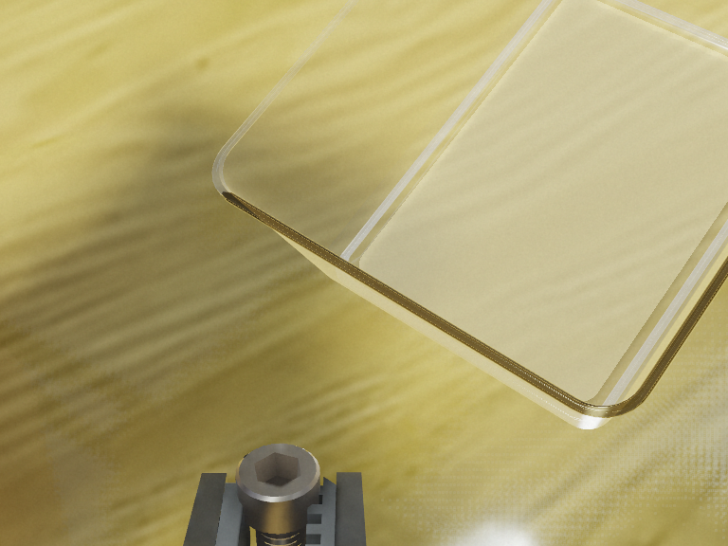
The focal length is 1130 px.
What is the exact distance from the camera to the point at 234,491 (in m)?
0.158

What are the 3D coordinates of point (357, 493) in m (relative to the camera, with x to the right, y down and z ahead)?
(-0.001, 0.031, 0.157)

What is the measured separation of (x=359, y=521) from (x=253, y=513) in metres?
0.015

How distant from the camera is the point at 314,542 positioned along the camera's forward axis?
0.151 m

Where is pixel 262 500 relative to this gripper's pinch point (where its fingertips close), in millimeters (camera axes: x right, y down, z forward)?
(-2, -4, -11)

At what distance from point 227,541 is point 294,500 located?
10mm

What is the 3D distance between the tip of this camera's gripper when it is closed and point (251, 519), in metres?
0.009

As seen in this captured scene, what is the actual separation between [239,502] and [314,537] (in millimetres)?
12

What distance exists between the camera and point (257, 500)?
0.499 feet

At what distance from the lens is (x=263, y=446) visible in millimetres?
160

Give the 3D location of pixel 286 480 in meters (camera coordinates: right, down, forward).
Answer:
(-0.011, 0.030, 0.160)

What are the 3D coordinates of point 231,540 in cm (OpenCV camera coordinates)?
(-1.8, 3.5, 14.9)

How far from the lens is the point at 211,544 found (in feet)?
0.485

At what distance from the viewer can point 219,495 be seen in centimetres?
15.7

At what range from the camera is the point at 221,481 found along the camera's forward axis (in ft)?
0.523

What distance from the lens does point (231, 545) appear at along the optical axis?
5.84 inches

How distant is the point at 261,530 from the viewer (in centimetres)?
15.5
